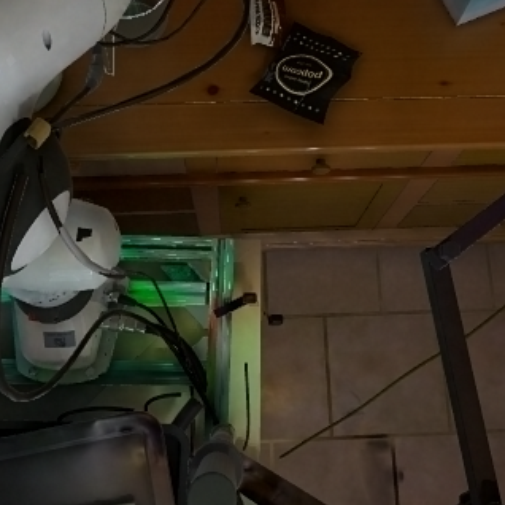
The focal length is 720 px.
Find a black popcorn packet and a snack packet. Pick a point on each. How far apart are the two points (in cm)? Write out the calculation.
Black popcorn packet: pixel (308, 94), depth ≈ 112.1 cm
Snack packet: pixel (265, 23), depth ≈ 115.9 cm
Gap in the image plane ≈ 13.7 cm
Depth gap = 115.9 - 112.1 = 3.8 cm
Straight-line distance = √(gap in the image plane² + depth gap²) = √(13.7² + 3.8²) = 14.2 cm
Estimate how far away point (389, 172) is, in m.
1.419
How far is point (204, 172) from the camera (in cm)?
139.1
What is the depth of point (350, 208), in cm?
171.8
